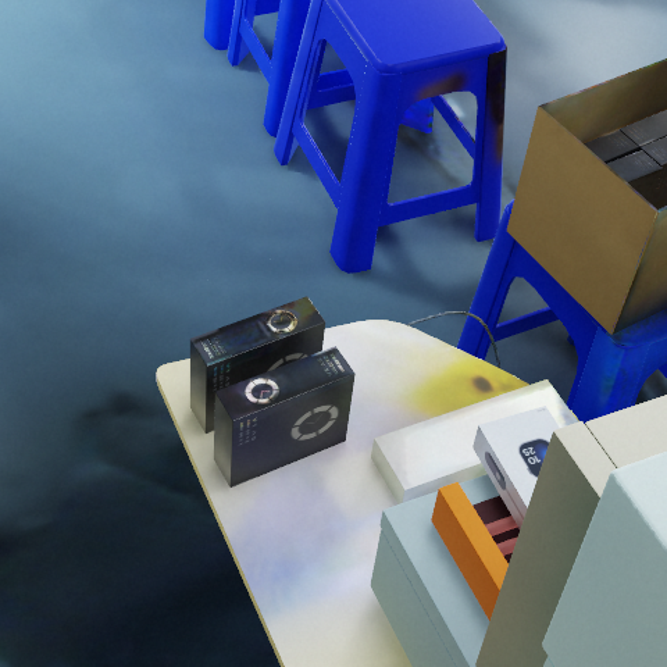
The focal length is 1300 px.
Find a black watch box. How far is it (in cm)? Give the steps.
Pixel: (280, 414)
Edge pixels: (214, 443), (352, 387)
Size in the image = √((352 - 214)² + (443 - 387)²) = 149 px
Physical size ≈ 16.8 cm
Depth = focal length · physical size / size in the image = 1300 · 16.8 / 149 = 146.6 cm
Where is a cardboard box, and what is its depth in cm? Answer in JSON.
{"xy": [575, 223], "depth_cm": 177.0}
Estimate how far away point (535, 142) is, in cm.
178.8
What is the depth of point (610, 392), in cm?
184.9
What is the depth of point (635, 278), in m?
1.71
